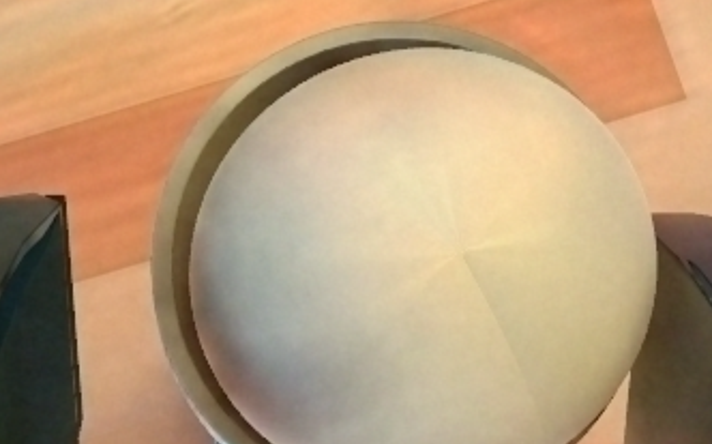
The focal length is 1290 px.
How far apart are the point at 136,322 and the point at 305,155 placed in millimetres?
150

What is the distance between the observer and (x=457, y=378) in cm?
9.7

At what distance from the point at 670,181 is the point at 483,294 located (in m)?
0.162

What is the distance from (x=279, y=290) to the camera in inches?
3.86

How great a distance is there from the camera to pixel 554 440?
0.106 metres

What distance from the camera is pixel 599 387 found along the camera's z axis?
0.104 m

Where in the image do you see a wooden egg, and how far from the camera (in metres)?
[457,329], 0.096 metres

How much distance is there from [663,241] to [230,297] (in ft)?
0.125

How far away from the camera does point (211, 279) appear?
0.341 ft

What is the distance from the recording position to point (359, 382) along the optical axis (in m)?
0.098

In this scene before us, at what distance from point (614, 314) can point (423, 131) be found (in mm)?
21

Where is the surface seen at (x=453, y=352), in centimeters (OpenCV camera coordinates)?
(0.7, 1.0, 9.6)

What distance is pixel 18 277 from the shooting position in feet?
0.326

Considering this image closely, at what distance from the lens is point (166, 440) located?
0.240 metres

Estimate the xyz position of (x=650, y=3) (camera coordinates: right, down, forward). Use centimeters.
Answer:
(5.8, -4.3, 25.5)
